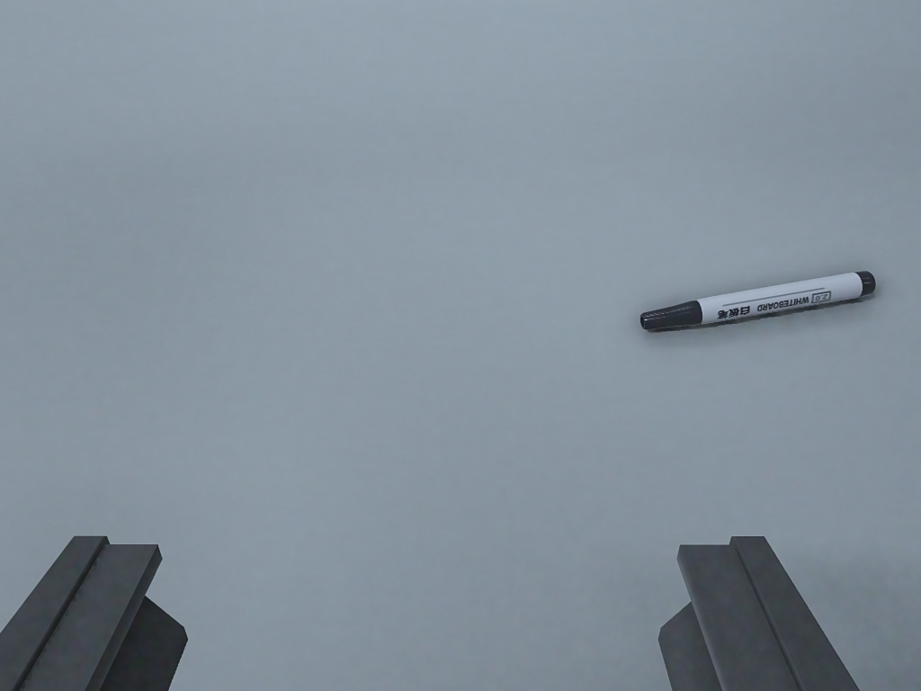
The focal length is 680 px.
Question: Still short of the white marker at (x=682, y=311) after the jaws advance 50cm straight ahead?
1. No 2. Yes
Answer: 1. No

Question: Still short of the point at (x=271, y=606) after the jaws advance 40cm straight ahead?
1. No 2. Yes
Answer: 1. No

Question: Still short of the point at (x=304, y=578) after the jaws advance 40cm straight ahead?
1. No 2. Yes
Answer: 1. No

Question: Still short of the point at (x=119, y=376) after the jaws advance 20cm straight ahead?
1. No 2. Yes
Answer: 2. Yes

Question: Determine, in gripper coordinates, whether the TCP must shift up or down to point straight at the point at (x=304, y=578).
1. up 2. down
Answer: 2. down

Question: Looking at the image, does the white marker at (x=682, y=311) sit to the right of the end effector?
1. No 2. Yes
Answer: 2. Yes

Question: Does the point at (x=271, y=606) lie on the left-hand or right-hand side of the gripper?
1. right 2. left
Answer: 2. left

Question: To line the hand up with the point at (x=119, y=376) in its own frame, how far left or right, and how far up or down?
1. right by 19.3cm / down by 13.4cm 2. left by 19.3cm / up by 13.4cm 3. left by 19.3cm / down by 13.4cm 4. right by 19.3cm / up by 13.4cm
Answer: 3. left by 19.3cm / down by 13.4cm

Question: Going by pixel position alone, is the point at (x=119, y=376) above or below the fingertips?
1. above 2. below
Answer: 1. above

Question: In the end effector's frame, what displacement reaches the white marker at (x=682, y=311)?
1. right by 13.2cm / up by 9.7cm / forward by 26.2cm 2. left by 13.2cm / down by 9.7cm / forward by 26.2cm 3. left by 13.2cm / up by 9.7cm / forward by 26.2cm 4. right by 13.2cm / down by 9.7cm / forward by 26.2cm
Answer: 4. right by 13.2cm / down by 9.7cm / forward by 26.2cm

